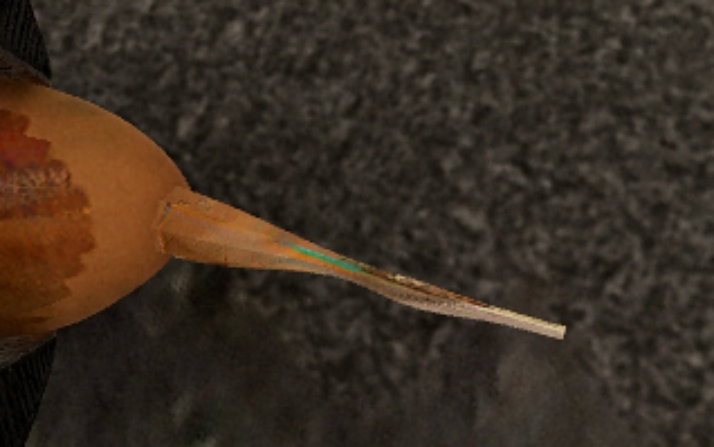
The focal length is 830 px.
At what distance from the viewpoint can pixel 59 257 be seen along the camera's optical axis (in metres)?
0.16

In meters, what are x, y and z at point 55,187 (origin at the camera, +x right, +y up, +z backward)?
(-0.058, 0.007, -0.160)

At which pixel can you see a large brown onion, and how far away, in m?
(88, 203), 0.162 m

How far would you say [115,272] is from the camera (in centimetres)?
17.0

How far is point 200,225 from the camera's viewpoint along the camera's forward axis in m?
0.17

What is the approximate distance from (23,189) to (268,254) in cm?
4.8

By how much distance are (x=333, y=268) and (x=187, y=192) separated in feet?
0.12

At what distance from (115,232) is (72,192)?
0.037 feet

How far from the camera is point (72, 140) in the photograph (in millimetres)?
165

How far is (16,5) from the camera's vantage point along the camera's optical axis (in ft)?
0.54

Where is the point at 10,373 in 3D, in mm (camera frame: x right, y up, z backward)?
(-66, -29, -158)

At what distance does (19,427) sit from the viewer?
0.531ft

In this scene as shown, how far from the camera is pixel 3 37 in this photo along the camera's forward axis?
0.16m

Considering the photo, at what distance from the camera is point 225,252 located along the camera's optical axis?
0.549 feet

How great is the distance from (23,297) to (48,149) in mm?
30
